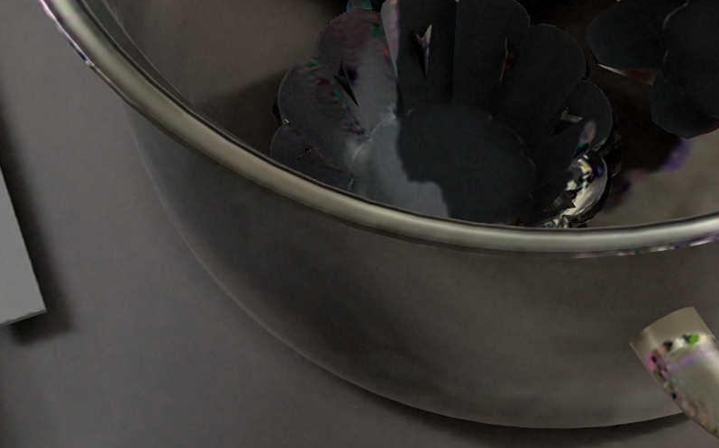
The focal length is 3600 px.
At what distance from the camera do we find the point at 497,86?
69.6 cm

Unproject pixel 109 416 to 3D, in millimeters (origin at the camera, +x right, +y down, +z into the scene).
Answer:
(-48, 37, 684)

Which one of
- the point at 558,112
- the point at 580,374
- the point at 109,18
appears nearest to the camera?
the point at 109,18

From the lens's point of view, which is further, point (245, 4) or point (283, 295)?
point (245, 4)

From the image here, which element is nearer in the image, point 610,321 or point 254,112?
point 610,321

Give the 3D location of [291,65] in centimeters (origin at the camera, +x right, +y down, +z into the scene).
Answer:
(-1.3, -3.2, 71.4)

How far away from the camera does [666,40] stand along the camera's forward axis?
0.713 metres

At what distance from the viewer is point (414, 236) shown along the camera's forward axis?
56.7cm

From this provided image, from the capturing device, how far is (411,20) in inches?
27.24

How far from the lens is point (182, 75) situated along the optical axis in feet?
2.340

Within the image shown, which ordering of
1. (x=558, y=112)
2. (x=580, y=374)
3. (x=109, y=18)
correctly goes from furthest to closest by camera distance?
(x=558, y=112) > (x=580, y=374) > (x=109, y=18)

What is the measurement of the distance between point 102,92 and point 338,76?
0.178ft

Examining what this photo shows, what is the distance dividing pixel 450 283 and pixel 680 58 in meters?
0.121

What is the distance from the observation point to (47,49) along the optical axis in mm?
720

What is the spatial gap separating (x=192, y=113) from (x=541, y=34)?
124mm

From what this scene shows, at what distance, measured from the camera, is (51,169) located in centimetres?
70.8

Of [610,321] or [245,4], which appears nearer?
[610,321]

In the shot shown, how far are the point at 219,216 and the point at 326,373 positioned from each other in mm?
59

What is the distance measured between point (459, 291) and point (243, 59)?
119 millimetres

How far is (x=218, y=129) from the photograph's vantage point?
578mm

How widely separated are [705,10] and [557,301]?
12.4 centimetres

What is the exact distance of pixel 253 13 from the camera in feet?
2.360

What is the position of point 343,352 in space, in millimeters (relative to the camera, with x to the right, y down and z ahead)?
(-3, 24, 660)
